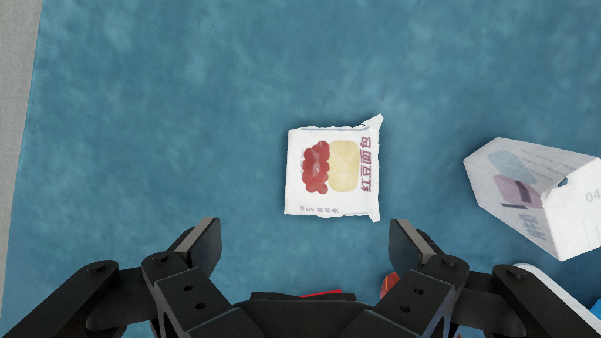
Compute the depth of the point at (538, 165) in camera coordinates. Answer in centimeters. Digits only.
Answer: 21.3
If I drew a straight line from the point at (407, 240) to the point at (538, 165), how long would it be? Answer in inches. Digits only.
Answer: 6.4
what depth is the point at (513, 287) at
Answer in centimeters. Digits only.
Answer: 8.7
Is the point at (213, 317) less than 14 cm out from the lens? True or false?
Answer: true
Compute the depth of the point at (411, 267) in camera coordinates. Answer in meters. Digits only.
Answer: 0.115
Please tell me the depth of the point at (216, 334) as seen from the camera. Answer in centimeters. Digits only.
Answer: 6.0
